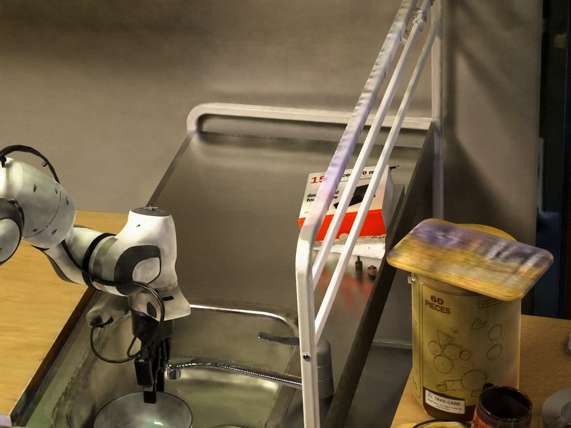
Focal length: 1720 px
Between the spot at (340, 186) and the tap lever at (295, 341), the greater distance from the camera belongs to the spot at (340, 186).
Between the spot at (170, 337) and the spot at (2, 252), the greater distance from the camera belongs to the spot at (170, 337).
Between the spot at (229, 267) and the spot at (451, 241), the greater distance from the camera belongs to the spot at (229, 267).
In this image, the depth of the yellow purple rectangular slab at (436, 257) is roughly 2.75 meters.
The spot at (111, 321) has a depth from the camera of 3.03 meters.
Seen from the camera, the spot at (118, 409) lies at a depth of 3.09 meters.
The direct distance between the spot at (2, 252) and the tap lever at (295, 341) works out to 0.58 meters.
